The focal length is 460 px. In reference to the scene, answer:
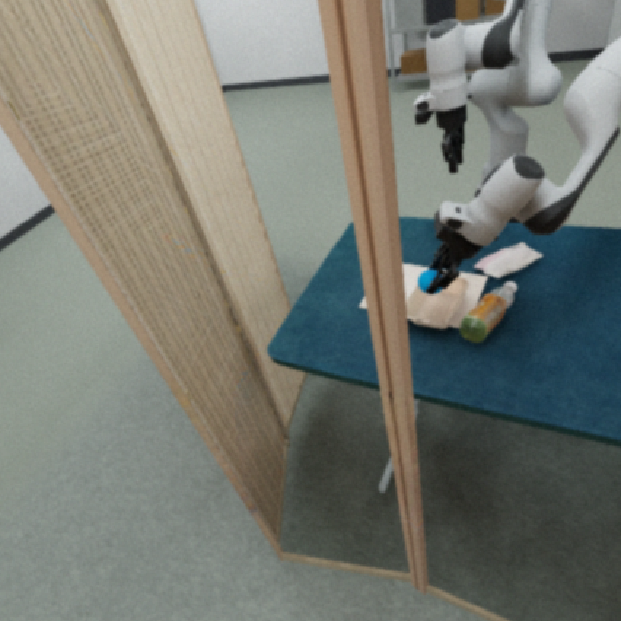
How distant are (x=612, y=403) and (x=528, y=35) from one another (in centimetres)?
101.5

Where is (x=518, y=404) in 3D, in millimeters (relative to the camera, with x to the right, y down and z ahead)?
(437, 198, 969)

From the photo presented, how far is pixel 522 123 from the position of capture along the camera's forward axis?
1410 millimetres

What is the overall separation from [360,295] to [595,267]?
2.030ft

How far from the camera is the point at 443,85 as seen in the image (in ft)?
3.618

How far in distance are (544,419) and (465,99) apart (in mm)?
763

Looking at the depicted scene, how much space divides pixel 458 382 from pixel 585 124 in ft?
1.947

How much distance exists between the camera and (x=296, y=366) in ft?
3.930

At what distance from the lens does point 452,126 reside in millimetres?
1162

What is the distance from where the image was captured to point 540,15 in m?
1.283

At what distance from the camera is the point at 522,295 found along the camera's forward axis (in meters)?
1.202

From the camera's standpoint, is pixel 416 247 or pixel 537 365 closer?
pixel 537 365

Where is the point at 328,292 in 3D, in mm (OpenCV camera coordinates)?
(56, -54, 1375)

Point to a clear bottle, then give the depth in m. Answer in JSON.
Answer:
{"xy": [491, 306], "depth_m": 1.109}

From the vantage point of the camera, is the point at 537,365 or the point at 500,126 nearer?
the point at 537,365

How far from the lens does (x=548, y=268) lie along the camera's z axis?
125.4 cm

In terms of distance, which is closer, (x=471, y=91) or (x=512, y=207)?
(x=512, y=207)

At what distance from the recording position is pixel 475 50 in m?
1.085
